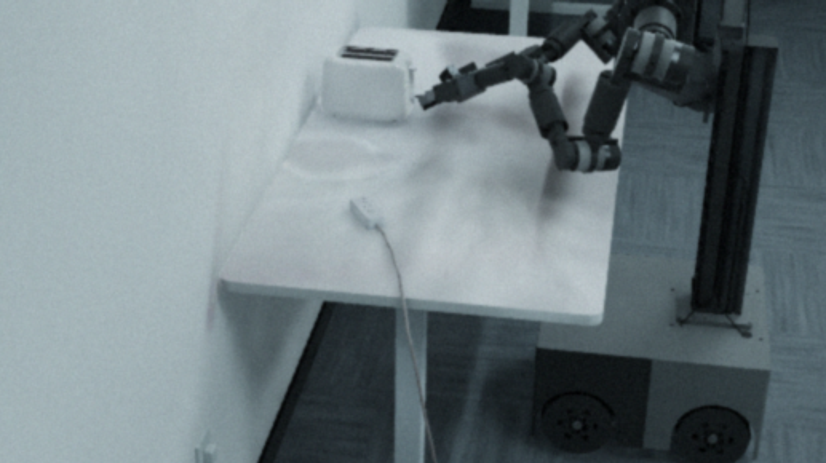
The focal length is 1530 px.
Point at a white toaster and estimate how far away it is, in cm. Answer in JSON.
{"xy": [353, 71], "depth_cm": 390.6}
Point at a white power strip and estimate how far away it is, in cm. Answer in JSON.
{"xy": [363, 205], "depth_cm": 347.3}
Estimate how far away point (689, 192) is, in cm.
533.8
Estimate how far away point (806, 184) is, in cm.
540.4
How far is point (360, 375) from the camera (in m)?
4.275
